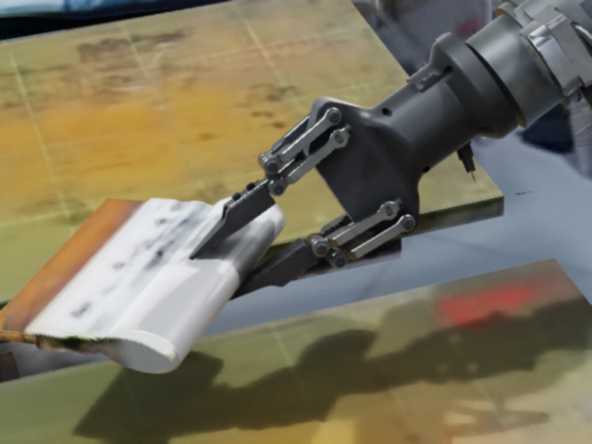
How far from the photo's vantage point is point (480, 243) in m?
2.803

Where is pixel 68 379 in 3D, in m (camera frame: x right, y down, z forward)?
(-0.143, 0.099, 1.059)

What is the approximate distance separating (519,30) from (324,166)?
13.6 centimetres

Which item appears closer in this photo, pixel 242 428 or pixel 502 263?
pixel 242 428

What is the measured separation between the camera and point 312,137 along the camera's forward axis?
0.960 m

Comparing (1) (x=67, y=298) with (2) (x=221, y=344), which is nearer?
(1) (x=67, y=298)

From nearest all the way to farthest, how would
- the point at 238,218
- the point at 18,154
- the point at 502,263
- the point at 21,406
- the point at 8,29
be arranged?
the point at 238,218 < the point at 21,406 < the point at 18,154 < the point at 8,29 < the point at 502,263

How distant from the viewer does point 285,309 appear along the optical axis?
2682 mm

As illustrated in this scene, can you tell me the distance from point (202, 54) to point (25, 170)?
222 mm

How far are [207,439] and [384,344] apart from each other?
13.8 centimetres

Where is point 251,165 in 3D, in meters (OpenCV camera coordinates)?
(-0.034, -0.043, 1.270)

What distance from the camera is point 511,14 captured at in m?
0.967

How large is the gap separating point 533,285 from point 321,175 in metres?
0.209

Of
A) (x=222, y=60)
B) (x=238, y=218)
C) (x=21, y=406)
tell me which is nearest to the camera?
(x=238, y=218)

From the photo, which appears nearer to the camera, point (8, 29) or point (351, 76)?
point (351, 76)

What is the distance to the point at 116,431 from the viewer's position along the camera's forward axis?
3.323ft

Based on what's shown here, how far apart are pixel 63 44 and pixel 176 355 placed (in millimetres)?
609

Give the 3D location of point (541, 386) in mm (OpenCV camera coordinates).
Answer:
(149, 100, 1022)

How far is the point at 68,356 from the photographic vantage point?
2.614m

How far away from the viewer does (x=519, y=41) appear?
961 mm

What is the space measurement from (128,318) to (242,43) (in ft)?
1.810

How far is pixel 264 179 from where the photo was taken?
0.979 metres

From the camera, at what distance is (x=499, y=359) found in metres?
1.047
